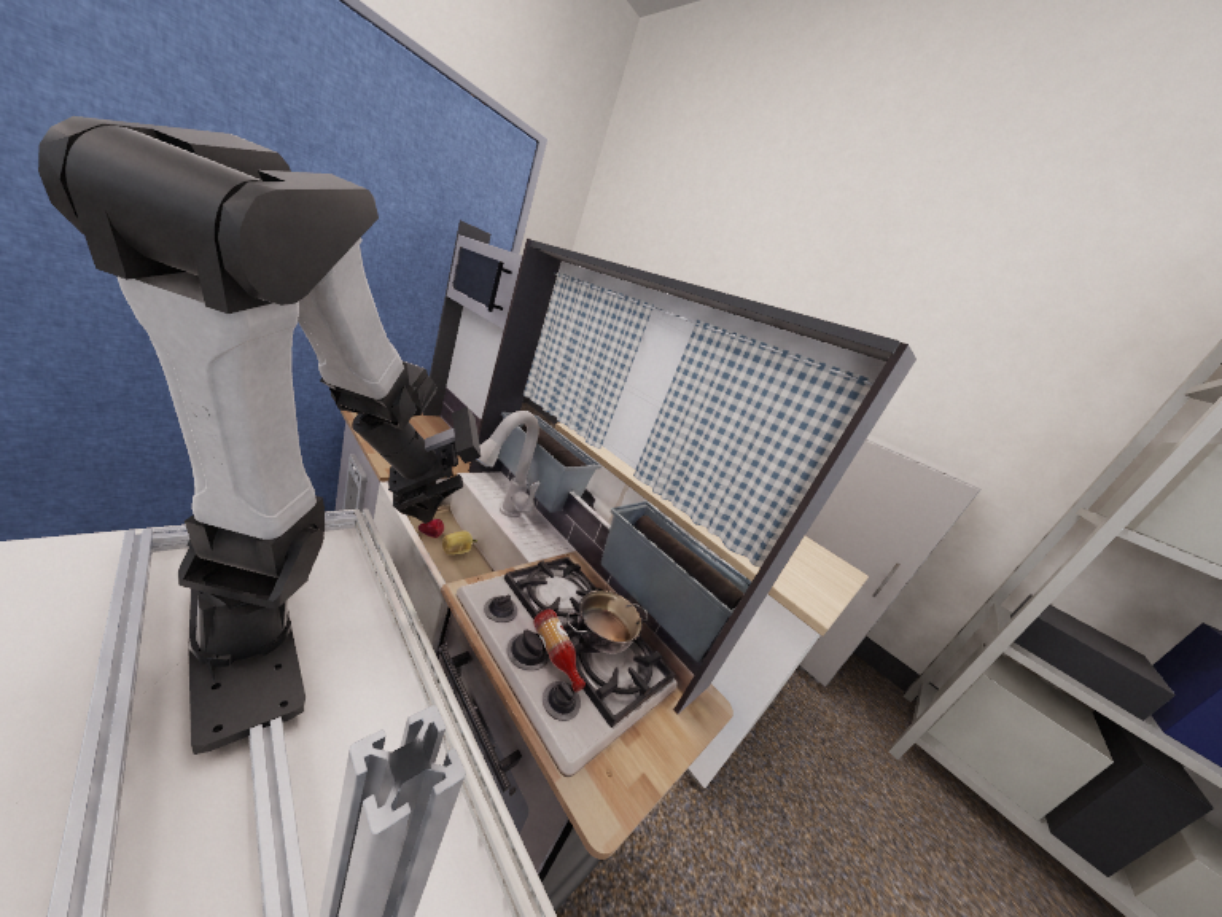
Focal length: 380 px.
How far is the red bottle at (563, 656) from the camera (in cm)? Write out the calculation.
Real span ~ 11.1 cm
Edge pixels: (541, 611), (580, 689)
Span in the image = sqrt((580 - 541)**2 + (689 - 611)**2) = 87 px
Distance from the camera = focal length * real span / span in the image = 380 * 11.1 / 87 = 48.5 cm
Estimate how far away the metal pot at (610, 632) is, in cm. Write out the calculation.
Real span ~ 9.6 cm
Edge pixels: (584, 597), (633, 641)
Span in the image = sqrt((633 - 584)**2 + (641 - 597)**2) = 66 px
Distance from the camera = focal length * real span / span in the image = 380 * 9.6 / 66 = 55.3 cm
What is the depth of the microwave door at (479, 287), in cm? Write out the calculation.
Real span ~ 14.8 cm
Edge pixels: (473, 311), (490, 245)
Span in the image = sqrt((490 - 473)**2 + (311 - 245)**2) = 68 px
Distance from the camera = focal length * real span / span in the image = 380 * 14.8 / 68 = 82.7 cm
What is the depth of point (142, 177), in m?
0.186
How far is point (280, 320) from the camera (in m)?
0.251
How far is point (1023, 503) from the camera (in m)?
1.385
